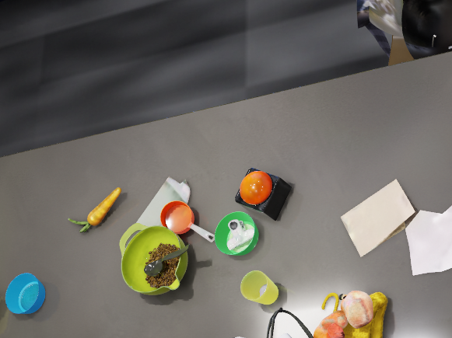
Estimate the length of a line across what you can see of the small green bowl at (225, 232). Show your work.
Real size ≈ 12.3 cm
Edges: (214, 233), (259, 233)
Size in the image = 259 − 214 = 45 px
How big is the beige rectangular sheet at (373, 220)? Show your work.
Real size ≈ 17.5 cm
Edges: (350, 236), (407, 198)
Size in the image = √((407 − 350)² + (236 − 198)²) = 69 px
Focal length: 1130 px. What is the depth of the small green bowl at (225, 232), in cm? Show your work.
Depth = focal length × real size ÷ size in the image = 1130 × 12.3 ÷ 45 = 308.9 cm
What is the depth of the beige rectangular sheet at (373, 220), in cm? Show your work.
Depth = focal length × real size ÷ size in the image = 1130 × 17.5 ÷ 69 = 286.6 cm
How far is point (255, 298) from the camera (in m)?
2.873
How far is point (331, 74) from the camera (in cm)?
419.9
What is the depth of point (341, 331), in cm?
265.1
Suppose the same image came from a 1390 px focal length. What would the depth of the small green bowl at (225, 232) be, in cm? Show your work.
Depth = focal length × real size ÷ size in the image = 1390 × 12.3 ÷ 45 = 379.9 cm
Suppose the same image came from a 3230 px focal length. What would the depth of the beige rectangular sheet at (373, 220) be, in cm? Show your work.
Depth = focal length × real size ÷ size in the image = 3230 × 17.5 ÷ 69 = 819.2 cm
